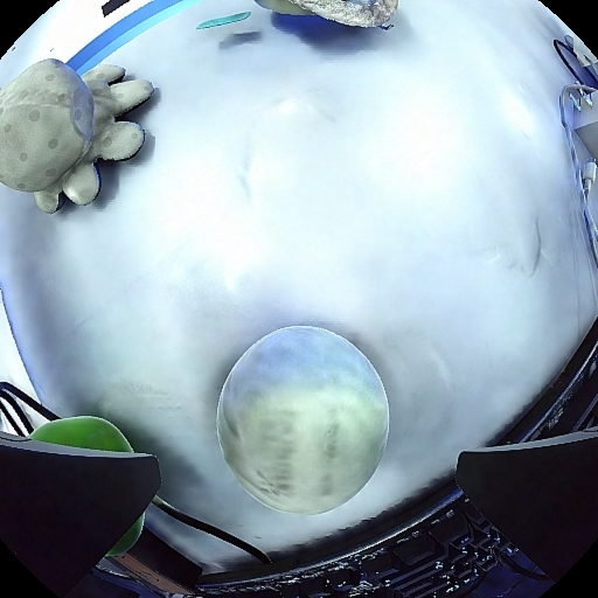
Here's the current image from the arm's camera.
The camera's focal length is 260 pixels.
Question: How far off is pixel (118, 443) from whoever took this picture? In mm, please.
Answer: approximately 98 millimeters

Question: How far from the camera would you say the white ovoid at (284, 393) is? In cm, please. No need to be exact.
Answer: approximately 7 centimeters

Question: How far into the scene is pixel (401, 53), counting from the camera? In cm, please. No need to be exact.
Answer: approximately 9 centimeters

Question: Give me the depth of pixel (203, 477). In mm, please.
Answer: approximately 122 millimeters

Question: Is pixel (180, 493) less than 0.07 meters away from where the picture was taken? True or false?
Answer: false

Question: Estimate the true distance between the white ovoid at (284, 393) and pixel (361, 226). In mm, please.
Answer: approximately 71 millimeters

